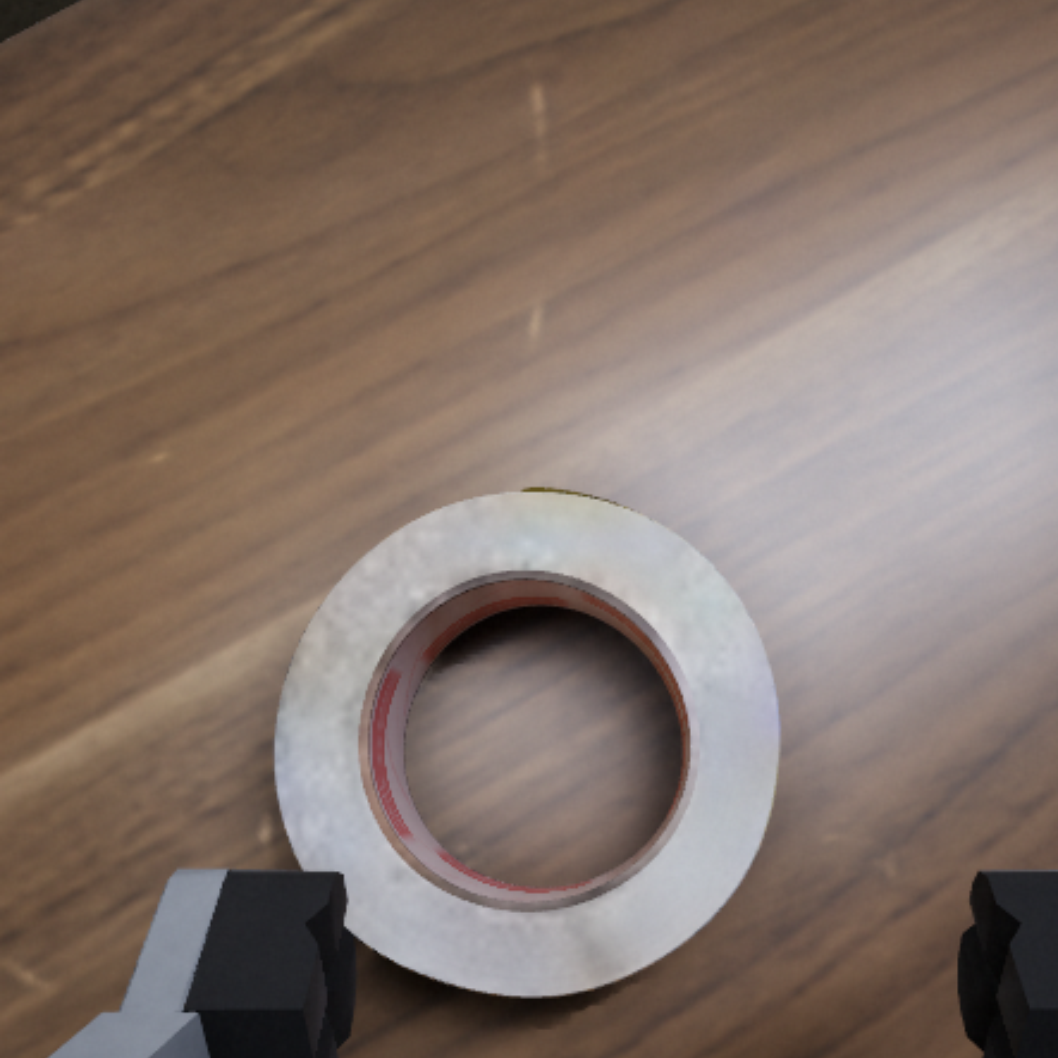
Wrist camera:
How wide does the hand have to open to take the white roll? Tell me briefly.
Best guess: 7 cm.
